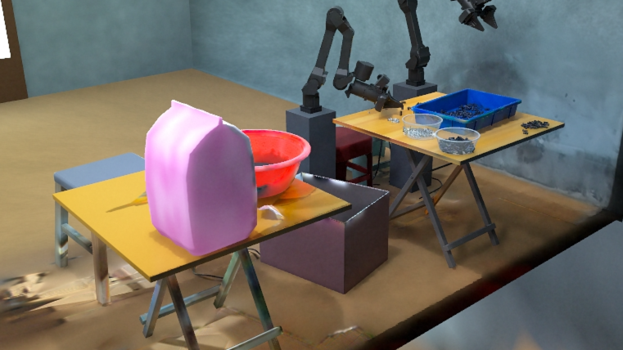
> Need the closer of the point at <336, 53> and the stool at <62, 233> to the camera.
The stool at <62, 233>
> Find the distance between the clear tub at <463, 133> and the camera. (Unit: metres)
2.23 m
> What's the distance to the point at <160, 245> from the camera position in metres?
1.60 m
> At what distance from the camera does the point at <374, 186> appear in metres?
3.19 m
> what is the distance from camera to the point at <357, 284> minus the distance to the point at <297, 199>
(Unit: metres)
0.53 m
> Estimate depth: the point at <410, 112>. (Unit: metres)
2.59 m
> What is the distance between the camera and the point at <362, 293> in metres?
2.31 m
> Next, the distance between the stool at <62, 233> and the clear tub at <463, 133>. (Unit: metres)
1.47 m
